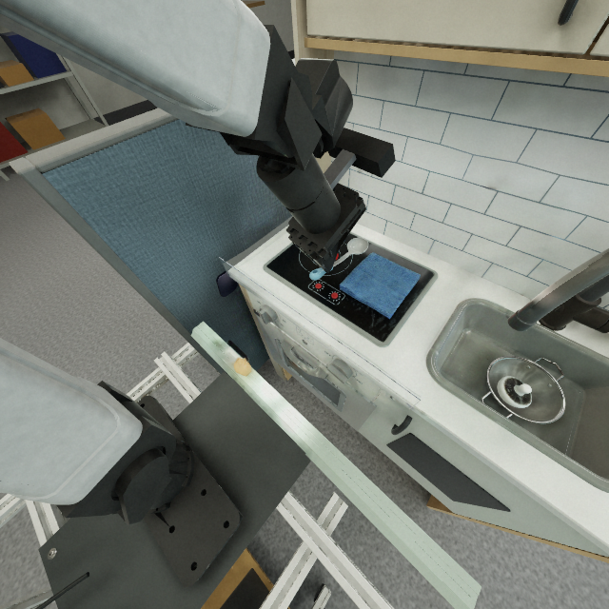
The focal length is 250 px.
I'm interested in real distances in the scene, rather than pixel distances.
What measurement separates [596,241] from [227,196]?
575 millimetres

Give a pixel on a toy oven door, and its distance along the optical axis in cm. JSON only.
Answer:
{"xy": [321, 386], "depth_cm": 64.3}

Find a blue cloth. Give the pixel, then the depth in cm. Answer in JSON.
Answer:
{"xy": [381, 284], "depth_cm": 43.5}

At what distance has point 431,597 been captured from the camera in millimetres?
649

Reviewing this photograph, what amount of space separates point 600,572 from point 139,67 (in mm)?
1309

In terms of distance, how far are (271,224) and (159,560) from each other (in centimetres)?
61.4

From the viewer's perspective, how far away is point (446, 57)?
0.815ft

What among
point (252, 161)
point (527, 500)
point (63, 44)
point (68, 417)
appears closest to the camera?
point (63, 44)

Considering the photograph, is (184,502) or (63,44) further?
(184,502)

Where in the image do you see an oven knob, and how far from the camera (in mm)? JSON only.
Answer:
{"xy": [335, 369], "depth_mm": 419}

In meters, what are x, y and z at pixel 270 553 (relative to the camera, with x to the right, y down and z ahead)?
(-0.099, 0.726, 0.716)

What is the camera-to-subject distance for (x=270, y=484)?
0.283 meters

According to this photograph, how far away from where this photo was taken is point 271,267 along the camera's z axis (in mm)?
485

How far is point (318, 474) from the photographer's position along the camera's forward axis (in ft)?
2.682

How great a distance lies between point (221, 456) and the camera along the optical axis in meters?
0.303

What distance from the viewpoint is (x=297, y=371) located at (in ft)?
2.351

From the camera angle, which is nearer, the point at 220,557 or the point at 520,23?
the point at 520,23

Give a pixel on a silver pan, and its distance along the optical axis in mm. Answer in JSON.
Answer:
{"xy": [548, 402], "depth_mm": 363}

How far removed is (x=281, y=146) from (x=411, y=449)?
21.49 inches

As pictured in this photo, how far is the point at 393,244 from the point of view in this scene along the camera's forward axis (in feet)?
1.664

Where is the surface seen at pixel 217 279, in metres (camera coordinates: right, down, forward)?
(-0.207, -0.060, 0.584)
